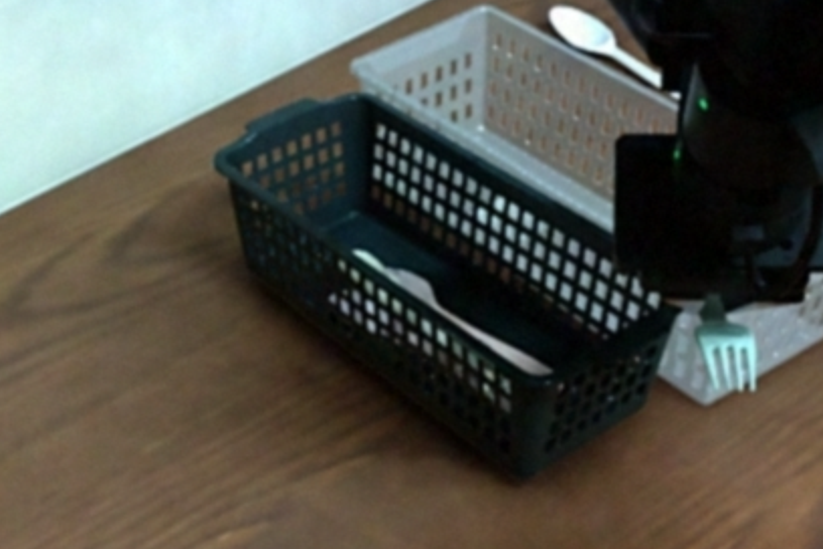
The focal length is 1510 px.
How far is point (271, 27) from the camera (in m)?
1.152
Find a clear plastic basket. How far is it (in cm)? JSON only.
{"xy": [388, 61], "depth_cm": 101.8}
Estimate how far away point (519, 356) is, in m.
0.888
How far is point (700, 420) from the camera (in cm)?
85.5
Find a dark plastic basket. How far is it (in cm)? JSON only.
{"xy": [537, 420], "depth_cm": 78.3}
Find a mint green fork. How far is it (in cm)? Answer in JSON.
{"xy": [709, 336], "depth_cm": 69.8}
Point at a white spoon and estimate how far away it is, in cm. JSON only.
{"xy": [561, 19], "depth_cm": 119.8}
